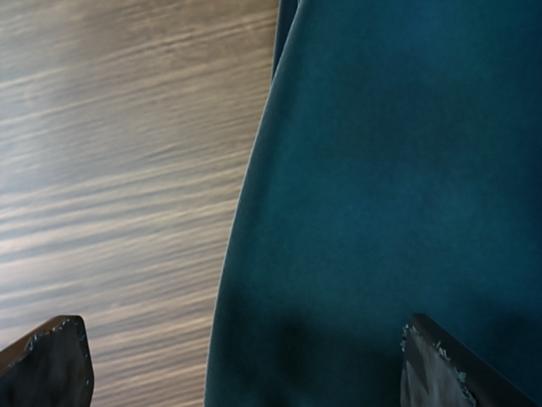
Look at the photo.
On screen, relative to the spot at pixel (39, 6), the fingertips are lower.
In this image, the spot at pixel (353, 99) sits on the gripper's right.
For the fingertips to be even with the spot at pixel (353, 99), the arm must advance 0.033 m.
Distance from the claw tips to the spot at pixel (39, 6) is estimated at 0.164 m.
